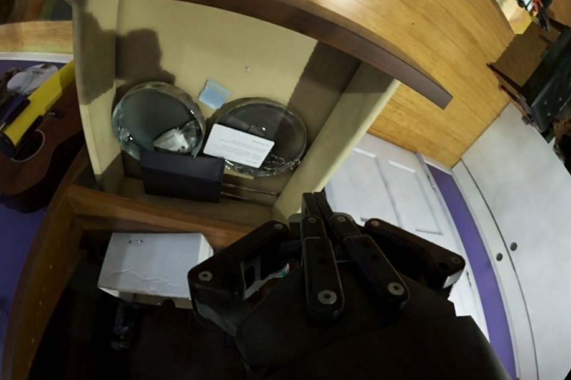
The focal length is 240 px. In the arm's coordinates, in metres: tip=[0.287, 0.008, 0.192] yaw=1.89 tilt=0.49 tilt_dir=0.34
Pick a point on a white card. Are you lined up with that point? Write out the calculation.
White card: pixel (250, 147)
Going straight down, the gripper lands at: (292, 91)
Gap right in the image ≈ -0.051 m
Gap up in the image ≈ -0.081 m
Image right, in the arm's axes = (cos(yaw), sin(yaw)) = (cos(1.89), sin(1.89)) = (-0.314, 0.949)
Image up, in the arm's axes = (-sin(yaw), cos(yaw)) = (-0.949, -0.314)
Move = gap right · image right + gap up · image up = -0.051 · (-0.314, 0.949) + (-0.081) · (-0.949, -0.314) = (0.093, -0.023) m
Goal = tip + move = (0.287, 0.008) + (0.093, -0.023) = (0.380, -0.015) m
Distance to move = √(0.093² + (-0.023)²) = 0.096 m
Lined up (within 0.02 m)? 0.096 ≥ 0.02, so no
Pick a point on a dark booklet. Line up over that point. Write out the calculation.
Dark booklet: pixel (181, 180)
Going straight down, the gripper lands at: (292, 91)
Gap right in the image ≈ -0.156 m
Gap up in the image ≈ -0.130 m
Image right, in the arm's axes = (cos(yaw), sin(yaw)) = (cos(1.89), sin(1.89)) = (-0.314, 0.949)
Image up, in the arm's axes = (-sin(yaw), cos(yaw)) = (-0.949, -0.314)
Move = gap right · image right + gap up · image up = -0.156 · (-0.314, 0.949) + (-0.130) · (-0.949, -0.314) = (0.172, -0.107) m
Goal = tip + move = (0.287, 0.008) + (0.172, -0.107) = (0.459, -0.099) m
Distance to move = √(0.172² + (-0.107)²) = 0.203 m
Lined up before moving (within 0.02 m)? 0.203 ≥ 0.02, so no
